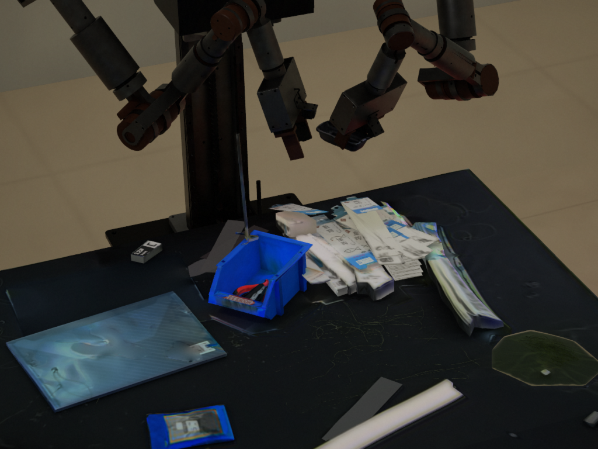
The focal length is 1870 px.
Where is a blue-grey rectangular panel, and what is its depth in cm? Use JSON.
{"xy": [163, 336], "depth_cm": 333.9}
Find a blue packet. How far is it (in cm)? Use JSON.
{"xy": [181, 425], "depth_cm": 310.7}
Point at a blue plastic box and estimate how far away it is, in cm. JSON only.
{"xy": [237, 269], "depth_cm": 344.7}
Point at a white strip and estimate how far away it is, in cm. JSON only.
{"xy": [374, 428], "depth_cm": 309.3}
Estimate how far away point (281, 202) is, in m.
4.439
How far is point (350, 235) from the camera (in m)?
3.575
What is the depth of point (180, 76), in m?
3.511
